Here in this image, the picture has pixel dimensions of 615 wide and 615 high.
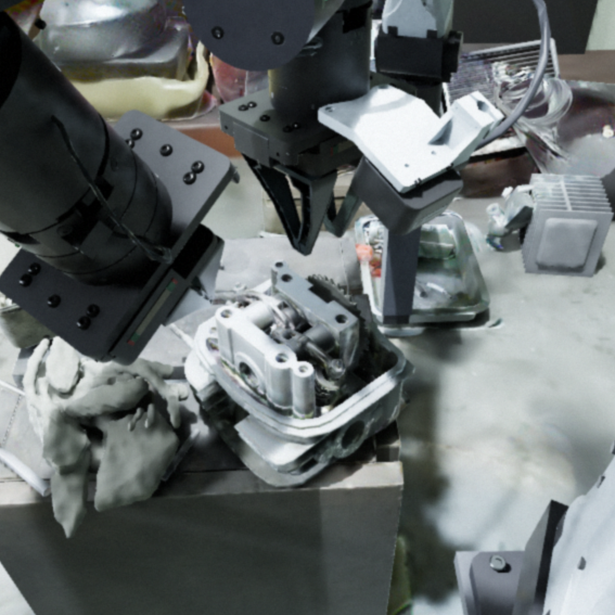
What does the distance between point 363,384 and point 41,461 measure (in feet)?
0.784

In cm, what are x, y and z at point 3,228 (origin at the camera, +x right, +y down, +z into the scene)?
(-10.4, -2.7, 22.7)

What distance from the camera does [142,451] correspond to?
46.3cm

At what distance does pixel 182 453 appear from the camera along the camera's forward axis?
0.490m

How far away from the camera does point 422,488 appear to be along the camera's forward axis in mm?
842

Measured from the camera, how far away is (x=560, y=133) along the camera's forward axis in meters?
1.100

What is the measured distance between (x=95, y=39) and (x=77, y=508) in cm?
108.5

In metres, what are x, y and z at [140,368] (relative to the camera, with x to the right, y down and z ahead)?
(-0.117, 0.042, 0.474)

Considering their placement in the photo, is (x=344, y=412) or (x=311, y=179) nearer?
(x=311, y=179)

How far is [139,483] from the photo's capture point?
0.457m

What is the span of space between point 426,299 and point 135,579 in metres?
0.664

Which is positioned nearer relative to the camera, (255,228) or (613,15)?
(255,228)

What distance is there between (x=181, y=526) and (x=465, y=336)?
631 mm

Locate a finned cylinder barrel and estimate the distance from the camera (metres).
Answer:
(566,205), 1.044 metres

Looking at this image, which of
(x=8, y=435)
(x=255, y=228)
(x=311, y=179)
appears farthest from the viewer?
(x=255, y=228)

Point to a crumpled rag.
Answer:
(115, 417)

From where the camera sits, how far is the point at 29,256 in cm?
29.5

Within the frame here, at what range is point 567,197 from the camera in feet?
3.466

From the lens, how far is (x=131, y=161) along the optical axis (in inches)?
9.91
